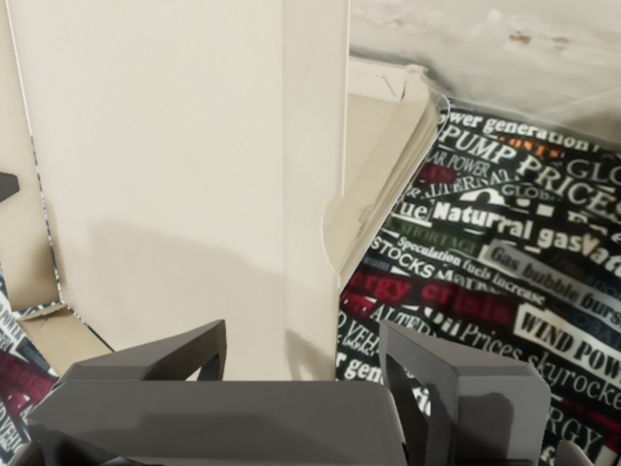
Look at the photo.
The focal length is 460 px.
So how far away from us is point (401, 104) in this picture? About 583mm.
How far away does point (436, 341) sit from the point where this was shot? About 127mm.
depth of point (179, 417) About 87mm.
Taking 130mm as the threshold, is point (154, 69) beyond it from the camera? Yes.
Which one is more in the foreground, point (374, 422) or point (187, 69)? Point (374, 422).
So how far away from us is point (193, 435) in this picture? About 84mm.
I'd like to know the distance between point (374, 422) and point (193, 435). About 33mm.
